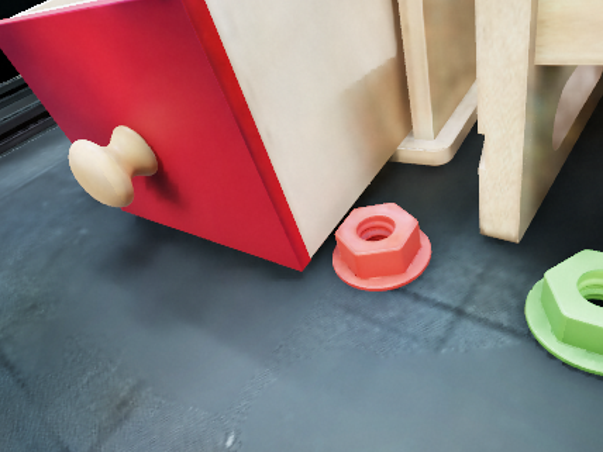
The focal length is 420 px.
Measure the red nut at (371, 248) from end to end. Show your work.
Physical span ≈ 3.4 cm
Edges: (332, 255), (428, 240)
Span in pixels = √((428 − 332)² + (255 − 240)²) = 97 px
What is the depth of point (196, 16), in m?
0.092
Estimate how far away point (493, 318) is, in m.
0.120
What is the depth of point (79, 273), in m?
0.191
